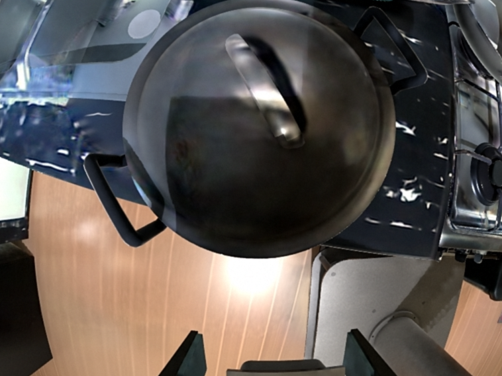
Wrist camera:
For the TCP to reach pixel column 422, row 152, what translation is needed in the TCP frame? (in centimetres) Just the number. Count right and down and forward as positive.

(17.9, -14.1, 12.8)

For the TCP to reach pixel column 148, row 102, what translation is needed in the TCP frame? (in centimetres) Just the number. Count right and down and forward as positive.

(-7.5, -14.8, 0.6)

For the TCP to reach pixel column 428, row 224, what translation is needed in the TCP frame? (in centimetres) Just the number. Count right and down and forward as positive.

(18.8, -5.6, 13.0)

